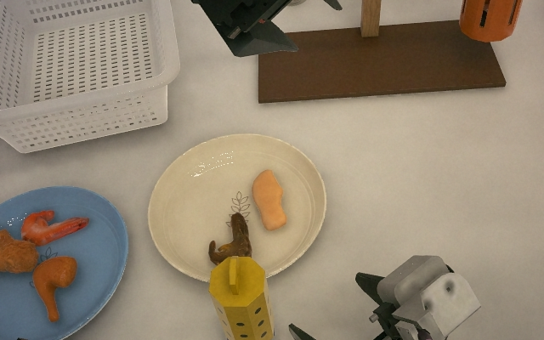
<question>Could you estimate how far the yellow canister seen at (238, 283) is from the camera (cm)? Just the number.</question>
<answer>45.3</answer>
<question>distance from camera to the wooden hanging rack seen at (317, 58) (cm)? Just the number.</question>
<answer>79.1</answer>
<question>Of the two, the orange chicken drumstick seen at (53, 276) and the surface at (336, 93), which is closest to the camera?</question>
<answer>orange chicken drumstick seen at (53, 276)</answer>
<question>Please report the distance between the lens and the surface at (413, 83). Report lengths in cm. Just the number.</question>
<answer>74.2</answer>
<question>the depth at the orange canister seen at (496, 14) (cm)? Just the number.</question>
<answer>66.9</answer>
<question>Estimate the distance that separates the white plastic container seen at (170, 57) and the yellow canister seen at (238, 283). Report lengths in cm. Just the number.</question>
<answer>32.8</answer>
